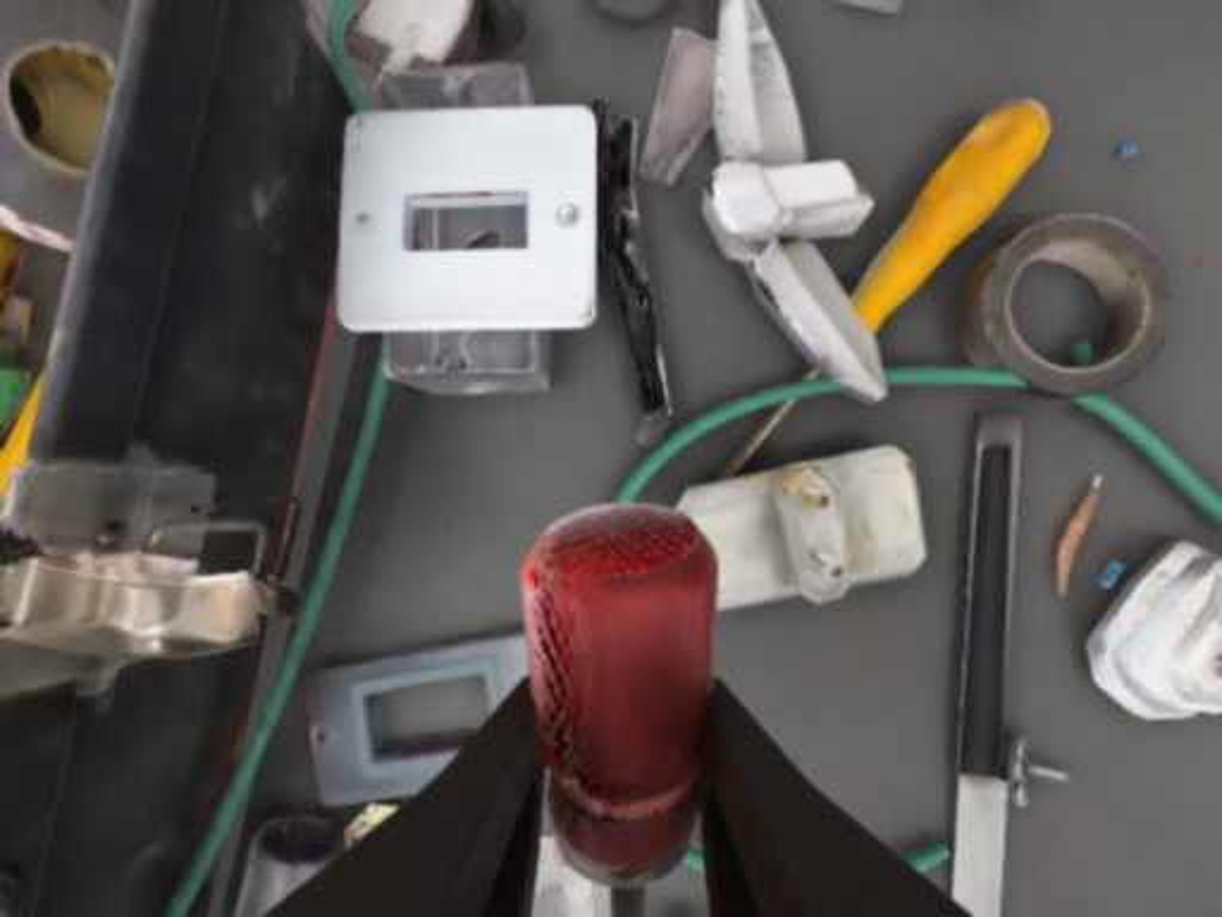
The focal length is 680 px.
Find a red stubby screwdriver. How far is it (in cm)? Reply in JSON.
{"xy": [647, 719], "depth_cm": 8.7}
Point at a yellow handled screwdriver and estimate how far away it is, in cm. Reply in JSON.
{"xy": [984, 154], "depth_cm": 21.5}
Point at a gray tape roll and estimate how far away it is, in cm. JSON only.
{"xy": [1134, 273], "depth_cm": 21.3}
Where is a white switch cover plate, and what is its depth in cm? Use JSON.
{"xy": [454, 161], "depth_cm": 20.0}
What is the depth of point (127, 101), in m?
0.129
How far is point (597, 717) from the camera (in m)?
0.087
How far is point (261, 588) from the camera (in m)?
0.143
